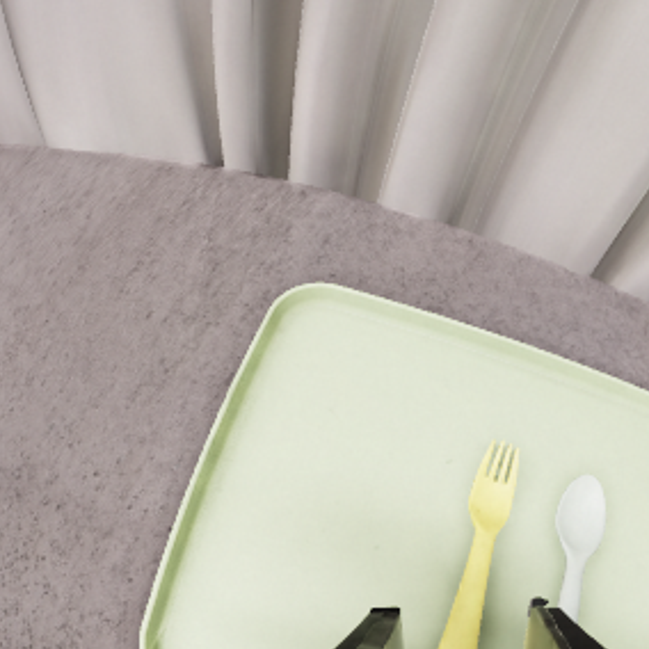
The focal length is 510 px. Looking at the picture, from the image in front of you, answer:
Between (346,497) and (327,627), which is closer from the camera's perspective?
(327,627)

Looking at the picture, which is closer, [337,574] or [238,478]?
[337,574]

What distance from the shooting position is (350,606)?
231 millimetres

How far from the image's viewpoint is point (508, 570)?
0.240m

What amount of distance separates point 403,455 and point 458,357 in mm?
80

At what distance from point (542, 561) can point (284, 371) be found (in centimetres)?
19.0

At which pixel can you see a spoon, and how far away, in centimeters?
(574, 503), 25.9 centimeters

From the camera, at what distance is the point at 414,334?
335mm

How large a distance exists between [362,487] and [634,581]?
0.174 meters

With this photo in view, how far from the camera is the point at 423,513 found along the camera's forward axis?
0.261m

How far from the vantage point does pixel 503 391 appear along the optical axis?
310mm

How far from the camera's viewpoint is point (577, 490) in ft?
0.858

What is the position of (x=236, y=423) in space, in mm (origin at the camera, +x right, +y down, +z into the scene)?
(-52, 55, 292)

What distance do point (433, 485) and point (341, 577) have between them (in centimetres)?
7.3

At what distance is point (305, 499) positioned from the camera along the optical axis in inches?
10.48

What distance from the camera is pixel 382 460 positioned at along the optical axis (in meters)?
0.280

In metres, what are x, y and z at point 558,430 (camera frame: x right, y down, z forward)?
(0.147, 0.064, 0.294)

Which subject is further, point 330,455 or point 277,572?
point 330,455
